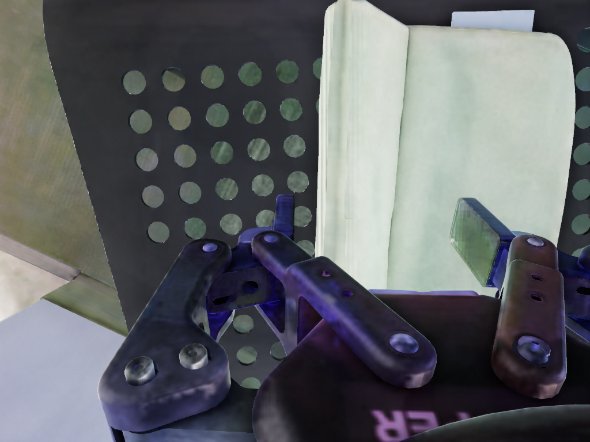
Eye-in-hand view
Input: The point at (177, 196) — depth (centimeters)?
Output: 22.8 cm
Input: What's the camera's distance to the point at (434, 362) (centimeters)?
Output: 7.1 cm
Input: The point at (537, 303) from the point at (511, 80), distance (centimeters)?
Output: 16.7 cm
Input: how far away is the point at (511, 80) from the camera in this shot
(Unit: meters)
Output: 0.207 m
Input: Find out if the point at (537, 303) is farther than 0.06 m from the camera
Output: yes
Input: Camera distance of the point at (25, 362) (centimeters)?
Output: 46.4 cm
